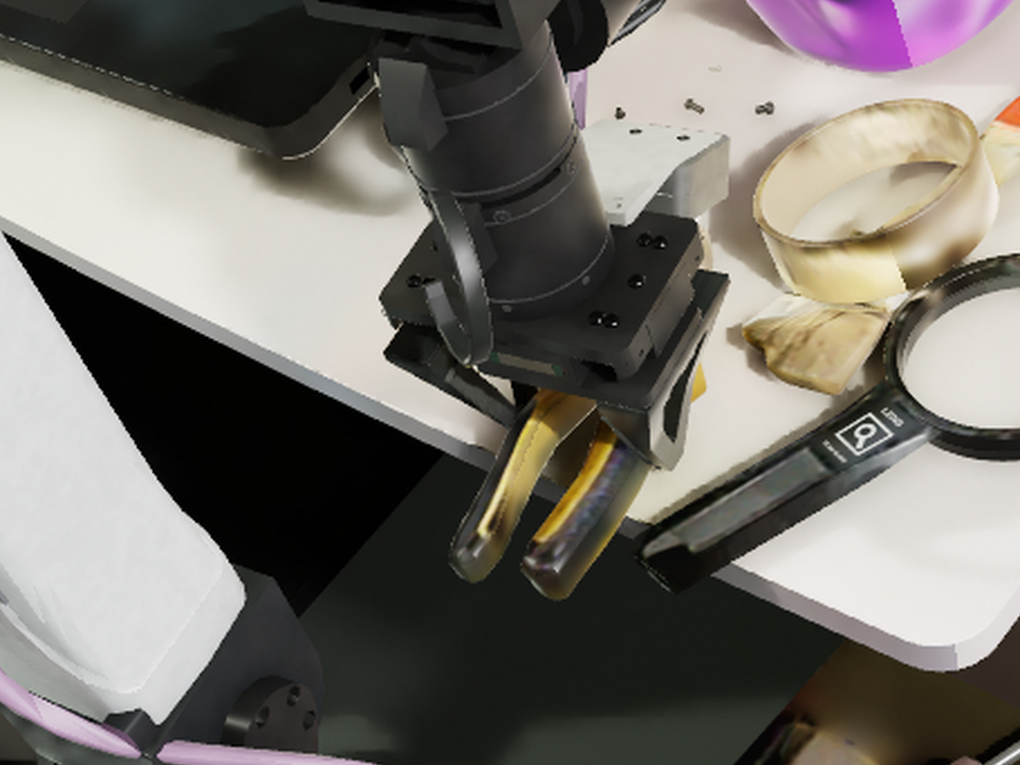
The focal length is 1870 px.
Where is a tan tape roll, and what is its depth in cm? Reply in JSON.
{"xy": [776, 212], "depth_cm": 77.1}
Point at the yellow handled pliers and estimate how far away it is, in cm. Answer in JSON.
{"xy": [550, 566], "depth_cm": 67.5}
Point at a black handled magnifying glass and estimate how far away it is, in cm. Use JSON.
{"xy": [987, 351], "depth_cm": 69.4}
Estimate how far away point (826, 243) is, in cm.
71.5
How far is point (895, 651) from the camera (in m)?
0.65
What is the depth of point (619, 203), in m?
0.66
